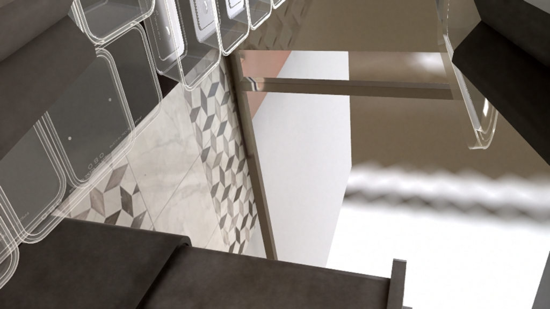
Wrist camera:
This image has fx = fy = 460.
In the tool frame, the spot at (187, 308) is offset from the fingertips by 9.1 cm left, 36.5 cm down and 21.0 cm forward.
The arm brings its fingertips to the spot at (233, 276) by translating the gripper 4.5 cm left, 36.0 cm down and 25.0 cm forward.
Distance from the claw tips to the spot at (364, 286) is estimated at 42.3 cm.
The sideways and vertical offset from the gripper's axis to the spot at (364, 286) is 9.6 cm right and 34.7 cm down.
